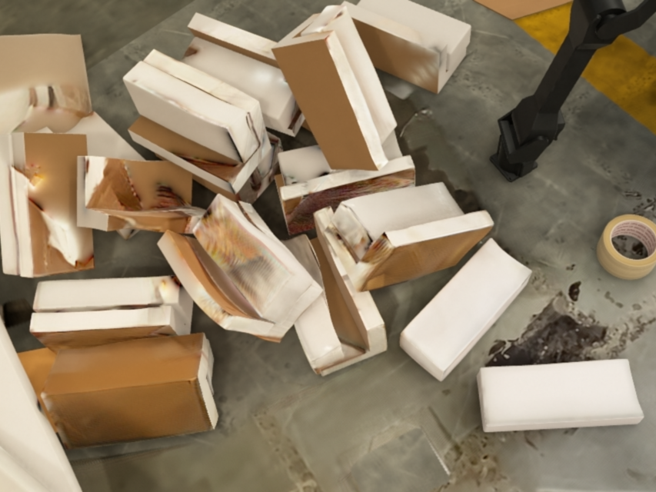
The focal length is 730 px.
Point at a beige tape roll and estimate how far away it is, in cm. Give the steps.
Pixel: (617, 267)
Edge pixels: (615, 276), (645, 218)
Size in the image = sqrt((645 - 615)^2 + (276 - 218)^2) = 65 px
True size ≈ 10.9 cm
Depth = focal length * true size / size in the image = 730 * 10.9 / 65 = 122.4 cm
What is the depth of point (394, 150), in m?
1.289
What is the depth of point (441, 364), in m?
1.132
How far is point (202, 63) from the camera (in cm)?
127.1
